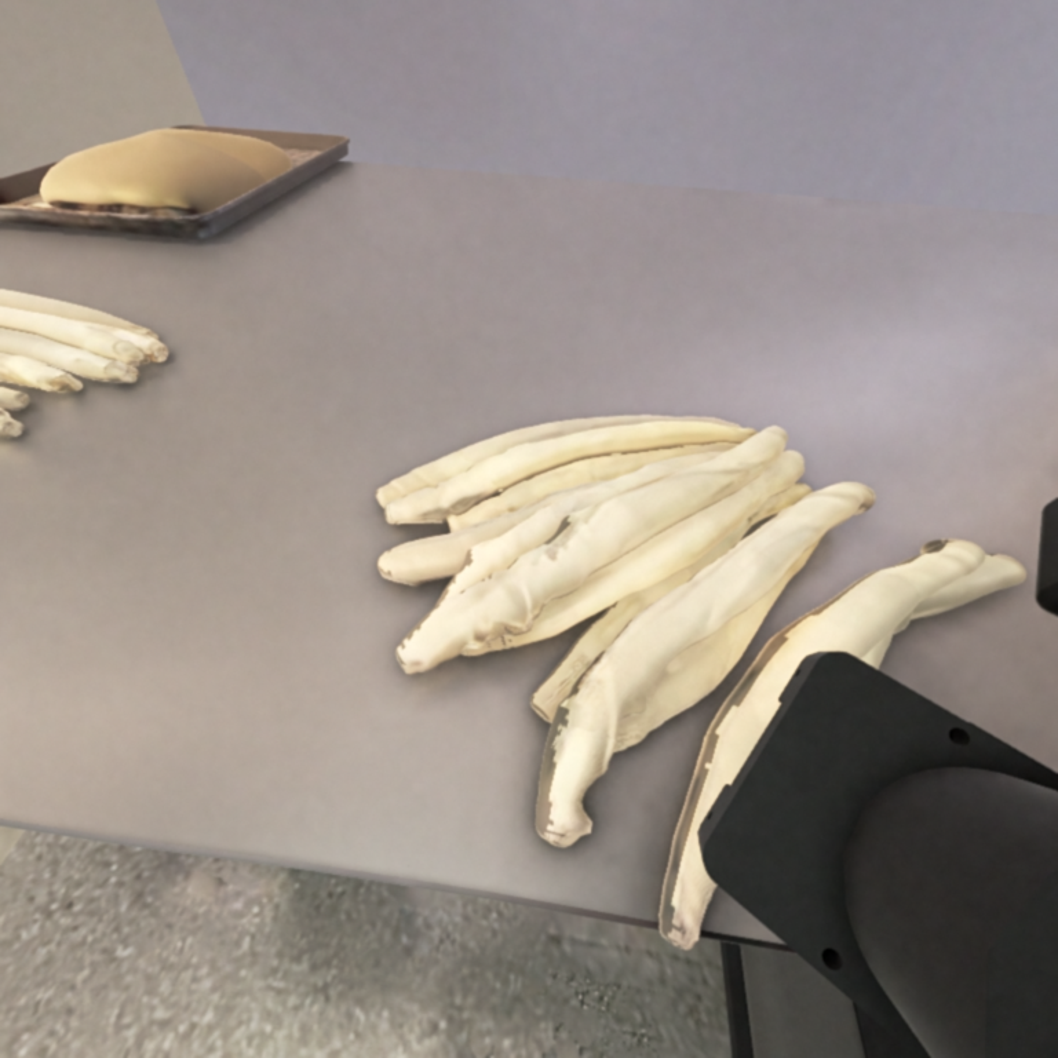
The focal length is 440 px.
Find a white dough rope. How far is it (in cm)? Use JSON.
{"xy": [635, 510], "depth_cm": 30.5}
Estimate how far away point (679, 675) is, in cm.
26.7
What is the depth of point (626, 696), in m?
0.244
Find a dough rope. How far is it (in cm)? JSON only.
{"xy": [649, 559], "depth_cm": 30.6}
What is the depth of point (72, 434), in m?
0.422
